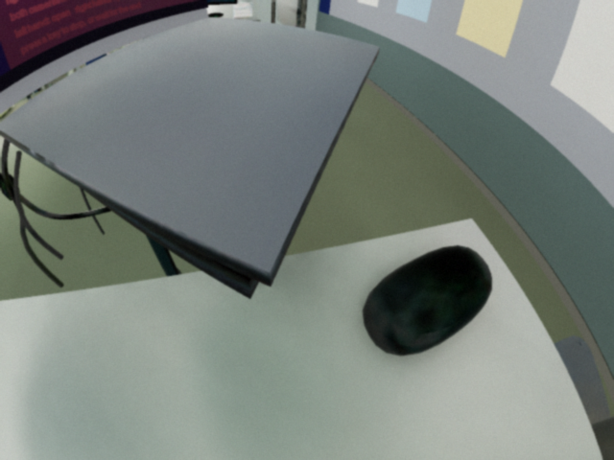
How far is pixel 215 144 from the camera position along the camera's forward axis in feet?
0.37

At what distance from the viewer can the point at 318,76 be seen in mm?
180

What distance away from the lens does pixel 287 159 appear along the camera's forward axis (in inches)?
4.46

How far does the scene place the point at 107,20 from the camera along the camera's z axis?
199 millimetres

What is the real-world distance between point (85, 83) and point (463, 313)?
1.064ft

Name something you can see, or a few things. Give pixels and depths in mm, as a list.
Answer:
- flat grey slab (253, 153): 112 mm

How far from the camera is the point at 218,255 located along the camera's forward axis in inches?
3.40

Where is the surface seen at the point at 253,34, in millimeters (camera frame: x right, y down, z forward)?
(-53, -193, 240)

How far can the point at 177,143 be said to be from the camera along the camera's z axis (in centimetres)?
11.4

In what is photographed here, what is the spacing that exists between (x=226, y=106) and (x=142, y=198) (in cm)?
6.7

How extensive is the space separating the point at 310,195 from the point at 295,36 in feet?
0.77

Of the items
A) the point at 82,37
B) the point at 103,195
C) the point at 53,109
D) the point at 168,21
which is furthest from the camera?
the point at 168,21

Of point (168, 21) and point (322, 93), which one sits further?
point (168, 21)

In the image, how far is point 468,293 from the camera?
0.533 ft

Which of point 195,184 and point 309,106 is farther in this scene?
point 309,106

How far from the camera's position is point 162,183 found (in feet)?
0.32

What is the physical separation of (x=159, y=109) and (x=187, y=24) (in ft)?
0.93

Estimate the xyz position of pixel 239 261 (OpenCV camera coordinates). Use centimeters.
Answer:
(-2.0, 0.9, 8.3)
